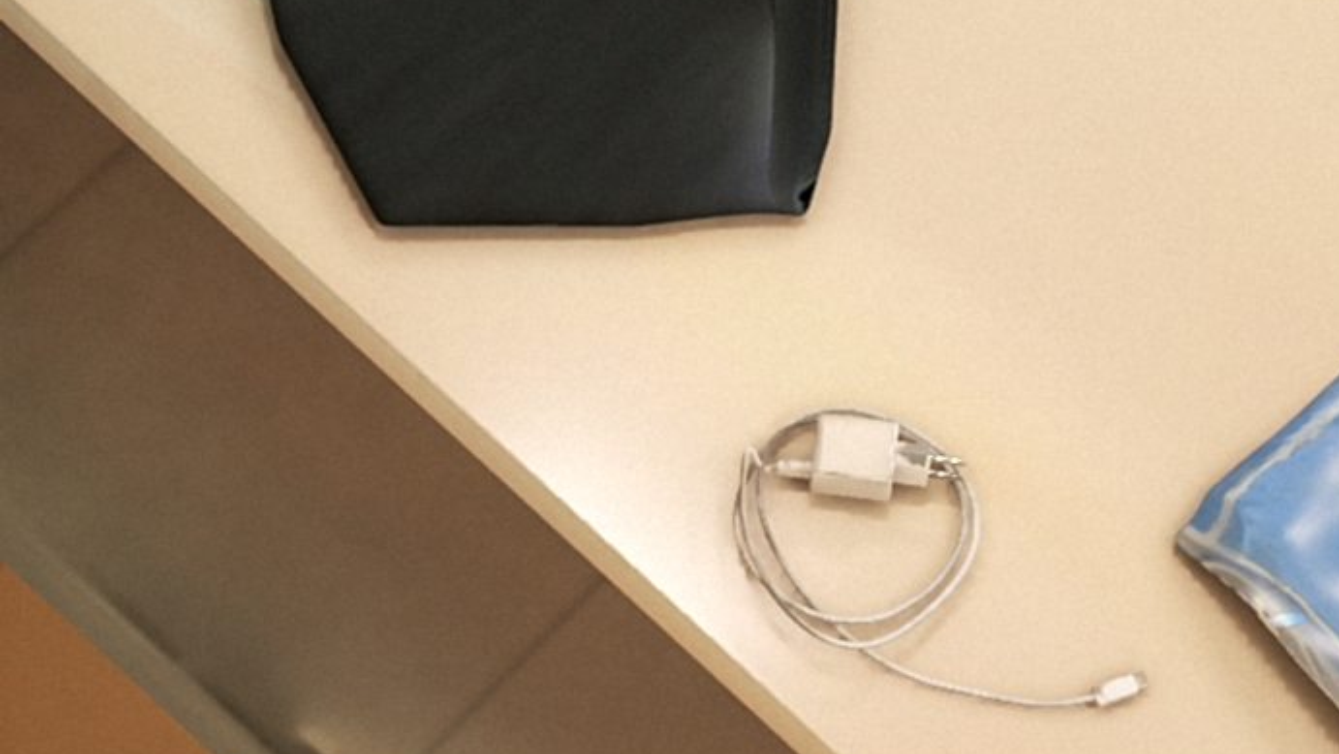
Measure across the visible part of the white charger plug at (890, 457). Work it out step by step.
Actual span ≈ 3.8 cm
Edge pixels: (886, 499), (895, 422)
Span in the image = sqrt((895 - 886)^2 + (499 - 422)^2) = 78 px
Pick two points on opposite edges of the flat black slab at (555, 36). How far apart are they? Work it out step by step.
Actual span ≈ 28.4 cm
Edge pixels: (277, 34), (836, 40)
Span in the image = sqrt((836 - 277)^2 + (40 - 34)^2) = 559 px
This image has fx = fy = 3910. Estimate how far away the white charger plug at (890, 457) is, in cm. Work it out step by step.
Distance from the camera = focal length * actual span / span in the image = 3910 * 3.8 / 78 = 190.5 cm
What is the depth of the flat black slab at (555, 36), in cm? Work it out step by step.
Distance from the camera = focal length * actual span / span in the image = 3910 * 28.4 / 559 = 198.6 cm
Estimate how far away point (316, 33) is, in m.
1.966
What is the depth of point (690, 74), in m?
1.982
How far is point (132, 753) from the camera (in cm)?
208.0
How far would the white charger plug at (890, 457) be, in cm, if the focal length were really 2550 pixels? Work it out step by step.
Distance from the camera = focal length * actual span / span in the image = 2550 * 3.8 / 78 = 124.2 cm
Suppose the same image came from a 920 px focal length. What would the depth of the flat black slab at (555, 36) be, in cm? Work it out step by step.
Distance from the camera = focal length * actual span / span in the image = 920 * 28.4 / 559 = 46.7 cm
